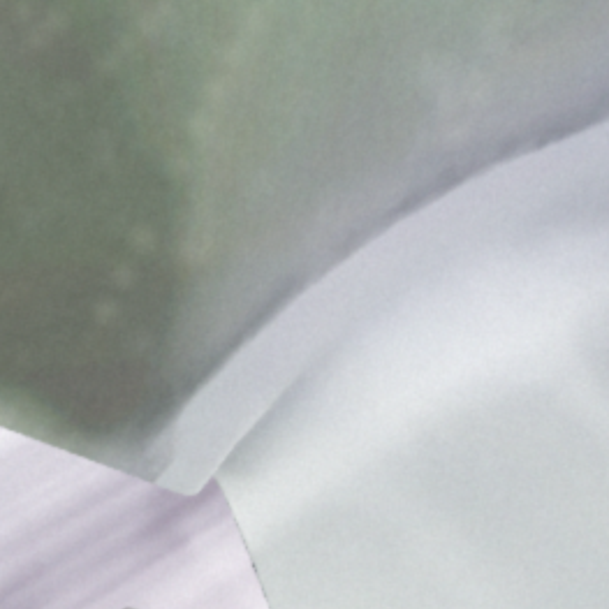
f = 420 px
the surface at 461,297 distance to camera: 32.6 cm.
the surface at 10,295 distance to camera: 6.3 cm.
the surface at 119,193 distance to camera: 7.7 cm.
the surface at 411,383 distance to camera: 31.5 cm.
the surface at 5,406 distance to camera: 6.7 cm.
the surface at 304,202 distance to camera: 14.3 cm.
